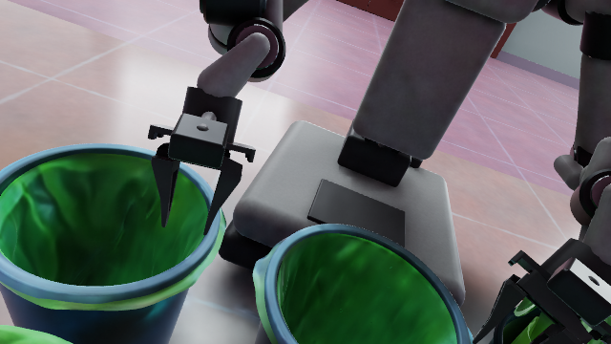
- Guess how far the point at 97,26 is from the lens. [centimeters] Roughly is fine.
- Approximately 165 centimeters.
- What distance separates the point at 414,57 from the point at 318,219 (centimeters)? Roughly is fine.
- Approximately 34 centimeters.
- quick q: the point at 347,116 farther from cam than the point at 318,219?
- Yes.
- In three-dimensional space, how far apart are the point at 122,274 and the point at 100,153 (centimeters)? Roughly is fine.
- Approximately 22 centimeters.
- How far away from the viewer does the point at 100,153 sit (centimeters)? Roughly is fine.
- Approximately 55 centimeters.
